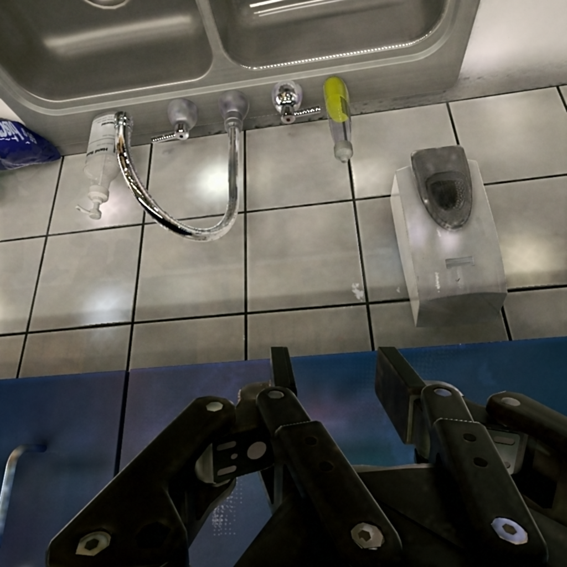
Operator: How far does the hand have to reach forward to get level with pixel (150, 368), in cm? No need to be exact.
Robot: roughly 11 centimetres
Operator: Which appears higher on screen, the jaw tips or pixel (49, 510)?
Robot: the jaw tips
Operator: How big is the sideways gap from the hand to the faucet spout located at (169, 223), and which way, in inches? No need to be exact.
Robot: left by 6 inches
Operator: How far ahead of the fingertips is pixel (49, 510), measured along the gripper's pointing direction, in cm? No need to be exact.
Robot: roughly 7 centimetres
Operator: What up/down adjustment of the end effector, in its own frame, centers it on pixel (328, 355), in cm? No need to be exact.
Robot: down by 4 centimetres
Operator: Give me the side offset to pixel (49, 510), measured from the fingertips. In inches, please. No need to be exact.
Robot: left by 7 inches
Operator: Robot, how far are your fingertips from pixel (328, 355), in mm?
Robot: roughly 103 millimetres
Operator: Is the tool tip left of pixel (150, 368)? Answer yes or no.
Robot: no
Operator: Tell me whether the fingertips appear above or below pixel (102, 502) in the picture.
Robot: above
